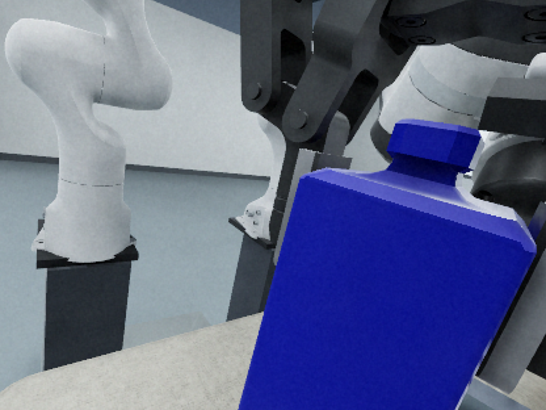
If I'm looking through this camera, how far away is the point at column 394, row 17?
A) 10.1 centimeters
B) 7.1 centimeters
B) 7.1 centimeters
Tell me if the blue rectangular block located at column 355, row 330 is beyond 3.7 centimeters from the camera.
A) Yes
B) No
A) Yes
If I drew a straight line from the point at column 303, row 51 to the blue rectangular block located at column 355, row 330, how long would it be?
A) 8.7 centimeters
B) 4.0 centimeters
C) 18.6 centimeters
A) 8.7 centimeters
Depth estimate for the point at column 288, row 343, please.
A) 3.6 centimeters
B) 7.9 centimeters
B) 7.9 centimeters
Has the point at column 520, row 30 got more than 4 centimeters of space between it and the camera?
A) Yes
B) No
A) Yes
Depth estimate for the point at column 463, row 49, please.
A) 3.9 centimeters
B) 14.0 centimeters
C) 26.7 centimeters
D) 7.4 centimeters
C) 26.7 centimeters
